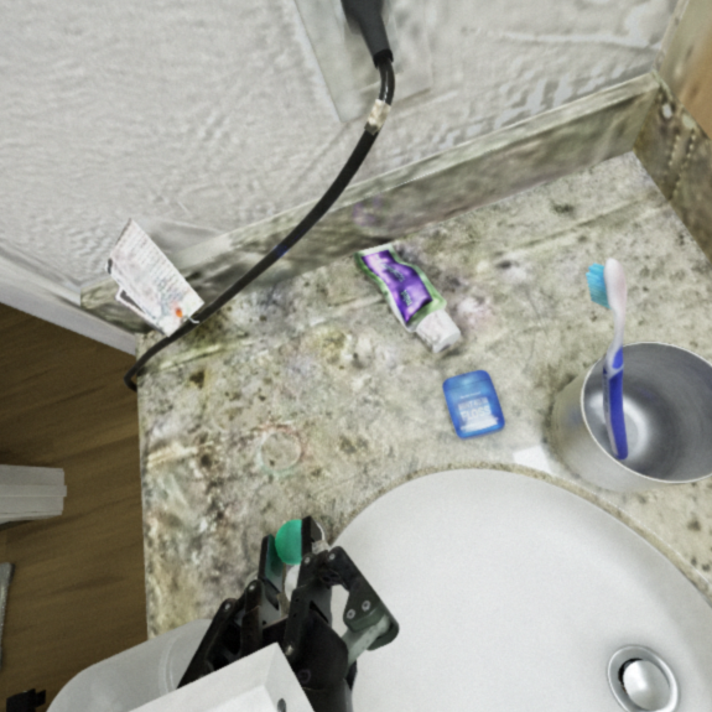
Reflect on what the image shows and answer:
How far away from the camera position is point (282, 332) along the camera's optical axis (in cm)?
44.8

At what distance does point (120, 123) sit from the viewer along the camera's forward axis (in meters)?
0.278

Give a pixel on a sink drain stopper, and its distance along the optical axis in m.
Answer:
(644, 675), 0.421 m

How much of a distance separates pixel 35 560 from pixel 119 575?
319 millimetres

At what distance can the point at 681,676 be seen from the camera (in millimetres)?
421

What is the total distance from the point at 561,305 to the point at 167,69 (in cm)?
34.7

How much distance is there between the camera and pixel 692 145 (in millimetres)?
328

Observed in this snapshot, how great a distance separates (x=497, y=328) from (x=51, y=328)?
1842 millimetres

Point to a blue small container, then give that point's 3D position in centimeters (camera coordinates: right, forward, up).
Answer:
(471, 403), at (9.4, 36.3, -3.7)

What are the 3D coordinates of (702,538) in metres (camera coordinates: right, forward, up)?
(0.241, 0.315, -0.125)

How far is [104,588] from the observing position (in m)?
1.336

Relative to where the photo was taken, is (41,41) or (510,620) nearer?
(41,41)

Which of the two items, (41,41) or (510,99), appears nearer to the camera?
(41,41)

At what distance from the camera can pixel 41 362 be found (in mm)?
1655

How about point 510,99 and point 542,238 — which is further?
point 542,238

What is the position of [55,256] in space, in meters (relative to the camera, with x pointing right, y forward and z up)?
(-0.264, 0.380, 0.089)

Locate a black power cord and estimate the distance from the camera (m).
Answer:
(364,3), 0.218 m

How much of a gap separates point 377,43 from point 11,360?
6.562ft

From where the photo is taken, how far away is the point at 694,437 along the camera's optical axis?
0.293 m

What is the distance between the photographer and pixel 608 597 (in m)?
0.446
